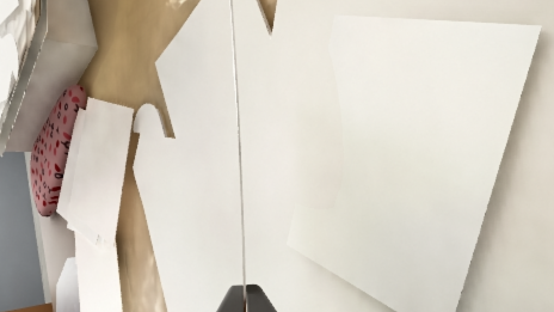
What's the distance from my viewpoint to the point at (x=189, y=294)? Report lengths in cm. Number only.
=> 31.4
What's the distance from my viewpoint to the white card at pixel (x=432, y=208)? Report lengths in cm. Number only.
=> 18.4
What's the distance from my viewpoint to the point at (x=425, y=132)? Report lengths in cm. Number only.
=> 18.7
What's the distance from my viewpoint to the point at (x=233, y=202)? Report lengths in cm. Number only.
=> 27.7
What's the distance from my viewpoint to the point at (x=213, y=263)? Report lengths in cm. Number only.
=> 29.2
